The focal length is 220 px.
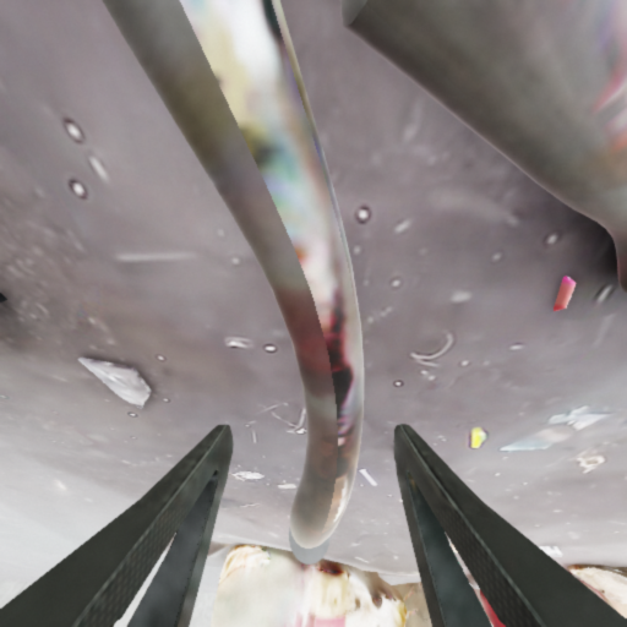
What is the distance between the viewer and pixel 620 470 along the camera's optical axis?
201 millimetres

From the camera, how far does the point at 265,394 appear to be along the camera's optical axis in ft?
0.61

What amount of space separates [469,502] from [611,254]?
5.00 inches

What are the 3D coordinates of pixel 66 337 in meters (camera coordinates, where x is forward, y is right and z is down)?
(0.145, -0.163, 0.016)

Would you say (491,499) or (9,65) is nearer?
(9,65)

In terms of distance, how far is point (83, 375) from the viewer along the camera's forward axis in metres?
0.17

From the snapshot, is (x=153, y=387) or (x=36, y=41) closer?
(x=36, y=41)

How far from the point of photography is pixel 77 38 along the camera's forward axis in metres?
0.07

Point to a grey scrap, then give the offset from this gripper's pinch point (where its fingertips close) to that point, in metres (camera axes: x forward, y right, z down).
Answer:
(138, 391), offset (0.081, -0.137, 0.011)

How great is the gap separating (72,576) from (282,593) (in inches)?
22.51

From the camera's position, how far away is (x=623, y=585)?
303 millimetres

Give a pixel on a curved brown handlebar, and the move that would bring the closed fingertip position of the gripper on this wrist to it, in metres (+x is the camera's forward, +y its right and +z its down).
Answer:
[222,104], offset (-0.067, -0.010, -0.074)

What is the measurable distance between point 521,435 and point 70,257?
1.070 feet

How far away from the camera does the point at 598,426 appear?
16.8 centimetres

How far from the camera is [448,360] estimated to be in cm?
14.5

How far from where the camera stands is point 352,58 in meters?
0.07

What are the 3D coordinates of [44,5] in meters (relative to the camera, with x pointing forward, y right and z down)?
(0.065, -0.080, -0.091)

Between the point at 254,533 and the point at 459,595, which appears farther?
the point at 254,533

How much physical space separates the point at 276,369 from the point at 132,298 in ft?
0.33
